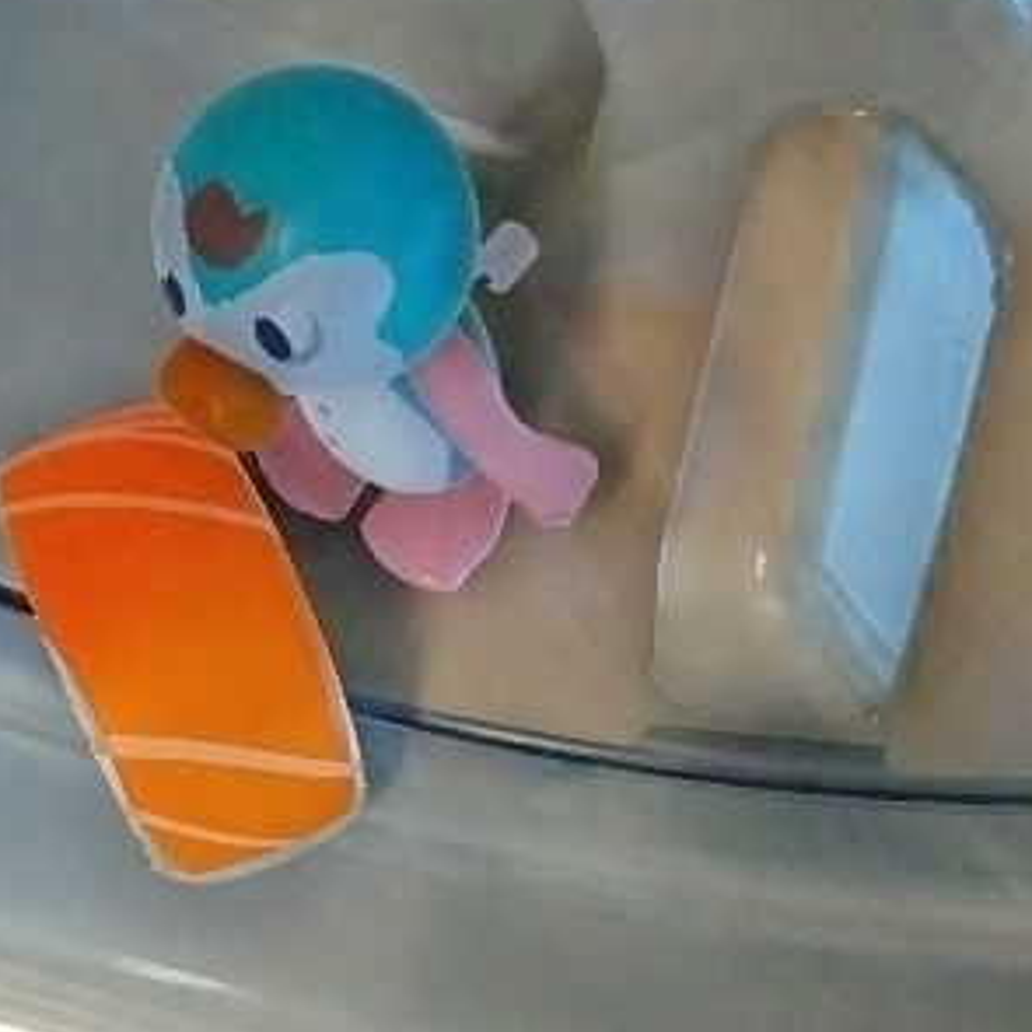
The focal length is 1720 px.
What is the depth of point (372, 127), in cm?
16.2
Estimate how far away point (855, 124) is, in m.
0.20
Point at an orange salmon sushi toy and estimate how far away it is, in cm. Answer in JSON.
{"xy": [141, 599], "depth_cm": 18.7}
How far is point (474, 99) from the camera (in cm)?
23.6
